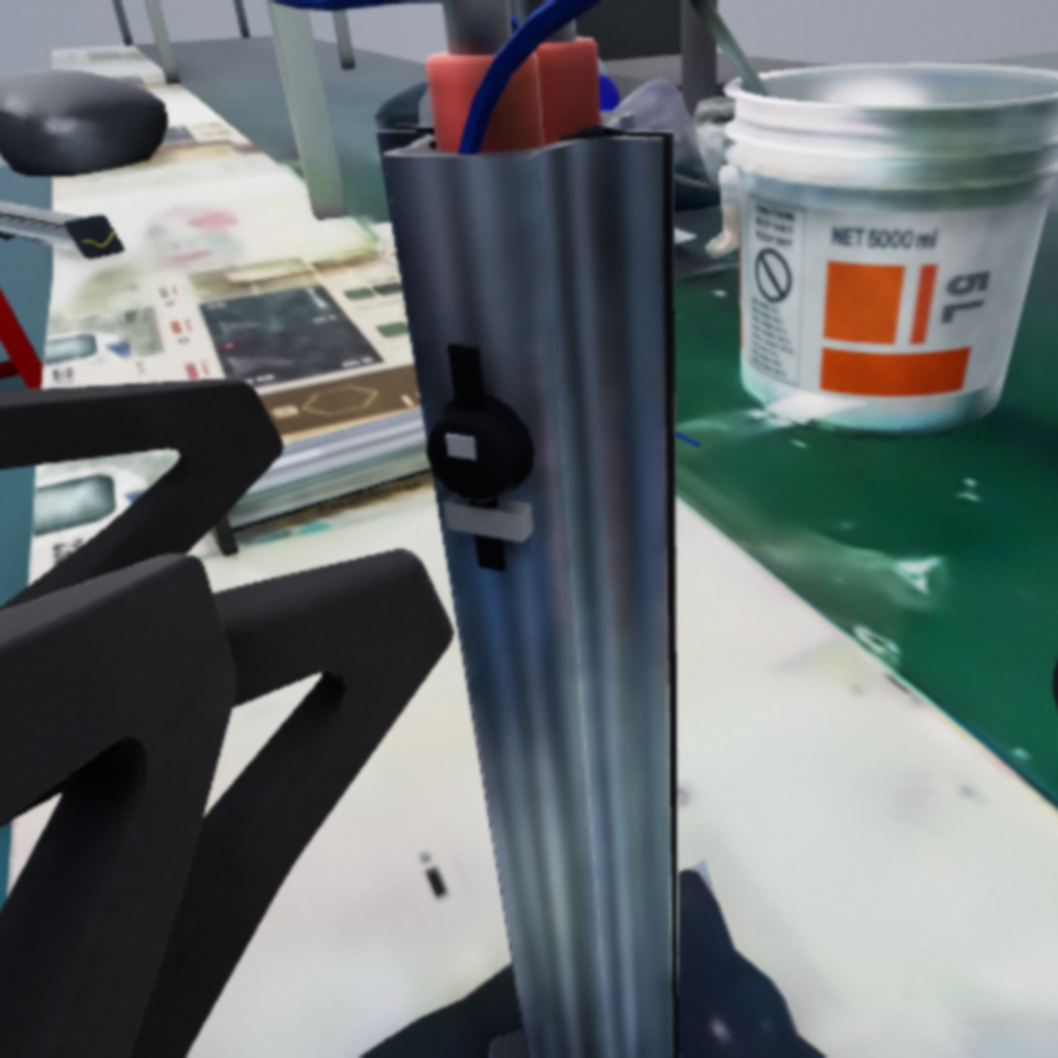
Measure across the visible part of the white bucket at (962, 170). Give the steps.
Real span: about 19.5 cm
Edge pixels: (723, 226), (1033, 261)
Apparent span = sqrt((1033 - 723)^2 + (261 - 226)^2) = 312 px
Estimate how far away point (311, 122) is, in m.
1.129
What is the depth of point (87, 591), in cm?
6.1
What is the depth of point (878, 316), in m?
0.560
